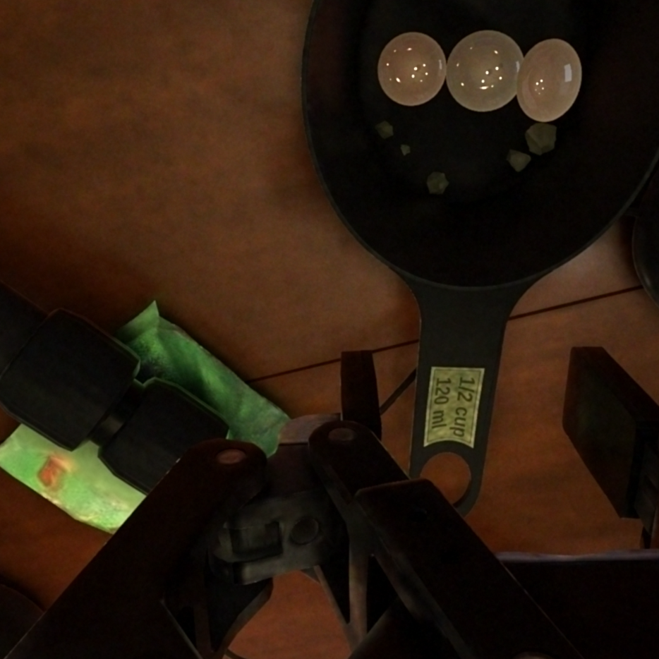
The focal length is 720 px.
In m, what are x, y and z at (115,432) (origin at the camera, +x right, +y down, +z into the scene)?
(-0.060, 0.029, 0.202)

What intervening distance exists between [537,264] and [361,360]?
5.2cm

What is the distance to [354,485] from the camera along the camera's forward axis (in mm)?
106

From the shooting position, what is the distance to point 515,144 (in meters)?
0.20

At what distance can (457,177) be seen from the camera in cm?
20.0

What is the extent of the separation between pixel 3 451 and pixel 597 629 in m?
0.20

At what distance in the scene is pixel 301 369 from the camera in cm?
23.3

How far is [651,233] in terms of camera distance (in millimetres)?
194

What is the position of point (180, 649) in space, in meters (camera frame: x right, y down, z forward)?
(-0.016, 0.035, 0.078)

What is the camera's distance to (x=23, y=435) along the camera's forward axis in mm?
233

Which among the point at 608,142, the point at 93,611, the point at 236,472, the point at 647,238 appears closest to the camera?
the point at 93,611

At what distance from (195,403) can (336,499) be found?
11.6 cm

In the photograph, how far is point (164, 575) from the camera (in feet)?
0.29

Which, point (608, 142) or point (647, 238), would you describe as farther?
point (647, 238)

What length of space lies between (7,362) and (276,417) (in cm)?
8.2

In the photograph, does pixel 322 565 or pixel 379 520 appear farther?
pixel 322 565

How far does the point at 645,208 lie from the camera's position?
0.20 m

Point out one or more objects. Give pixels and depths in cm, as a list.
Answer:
- glass pebble [536,77]: 17.4 cm
- thin cable [233,656]: 23.8 cm
